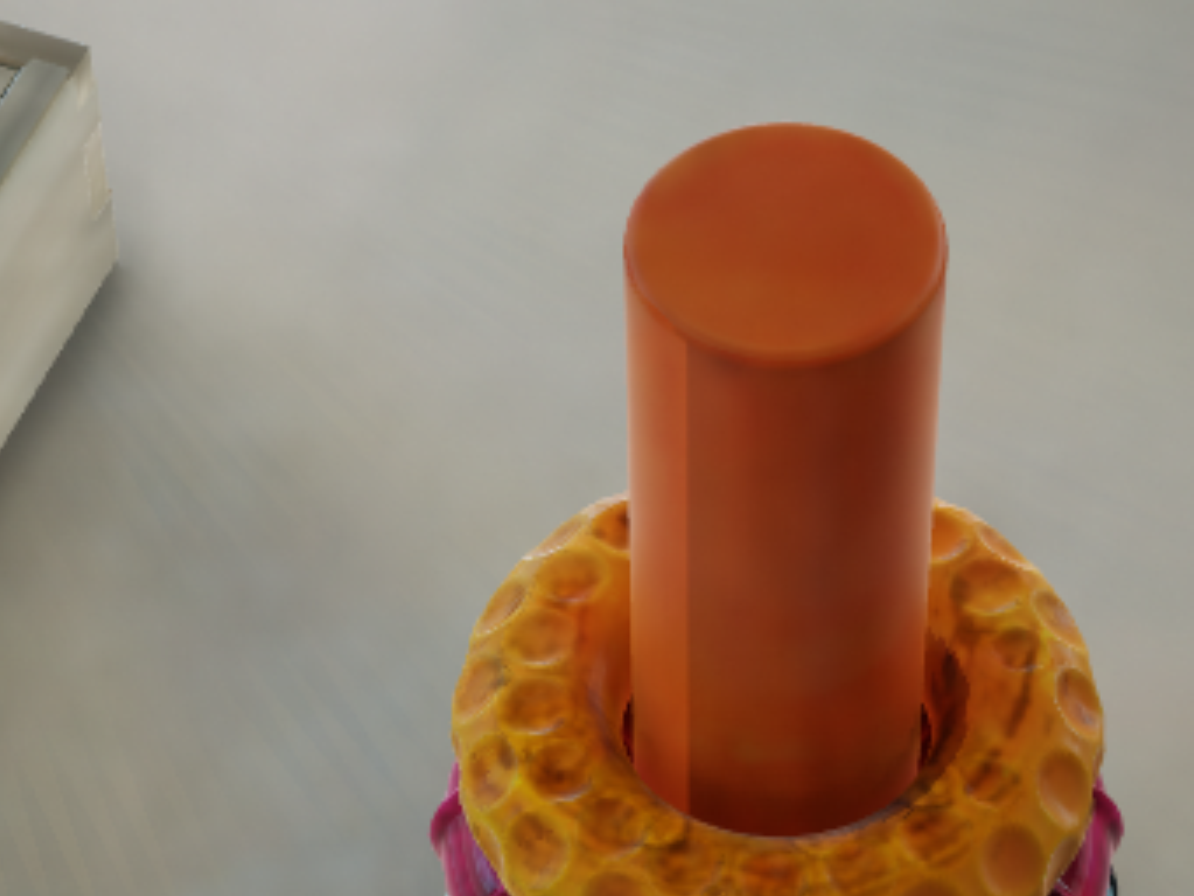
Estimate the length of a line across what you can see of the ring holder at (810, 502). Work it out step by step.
Actual size: about 3.9 cm
Opposite edges: (626, 479), (934, 479)
Size in pixels = 934 - 626 = 308 px
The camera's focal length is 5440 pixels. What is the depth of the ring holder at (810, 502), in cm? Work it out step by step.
Distance from the camera = focal length * actual size / size in pixels = 5440 * 3.9 / 308 = 68.9 cm
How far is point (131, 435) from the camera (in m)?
0.906
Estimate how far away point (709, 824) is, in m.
0.739
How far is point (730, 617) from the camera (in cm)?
70.0
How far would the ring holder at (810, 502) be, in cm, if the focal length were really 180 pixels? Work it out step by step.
Distance from the camera = focal length * actual size / size in pixels = 180 * 3.9 / 308 = 2.3 cm
